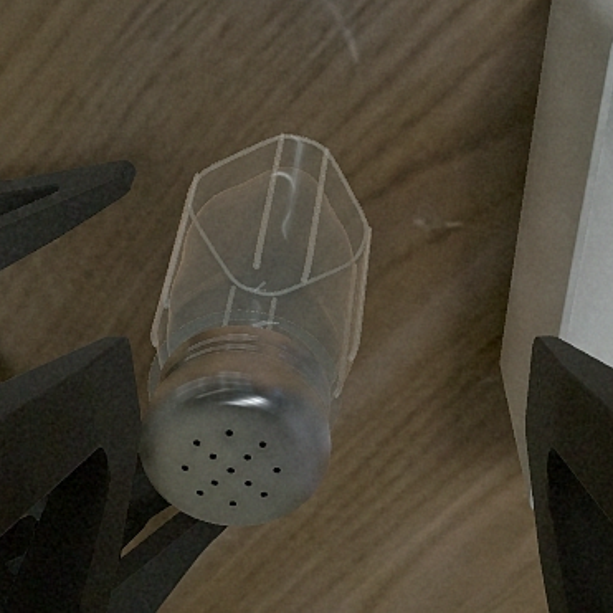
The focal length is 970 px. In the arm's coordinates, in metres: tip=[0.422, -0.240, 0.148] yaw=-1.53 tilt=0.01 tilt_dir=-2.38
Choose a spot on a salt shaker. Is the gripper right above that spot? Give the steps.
Salt shaker: pixel (263, 248)
Spot straight below the gripper: (351, 61)
Offset right in the image ~ -0.017 m
Offset up in the image ~ -0.020 m
Image right, in the arm's axes = (cos(yaw), sin(yaw)) = (cos(-1.53), sin(-1.53)) = (0.041, -0.999)
Image up, in the arm's axes = (-sin(yaw), cos(yaw)) = (0.999, 0.041)
Move = offset right * image right + offset up * image up = -0.017 * (0.041, -0.999) + (-0.020) * (0.999, 0.041) = (-0.021, 0.016) m
Goal = tip + move = (0.422, -0.240) + (-0.021, 0.016) = (0.401, -0.224) m
Distance to move = sqrt((-0.021)**2 + 0.016**2) = 0.026 m
Lined up (within 0.02 m)? 0.026 >= 0.02, so no
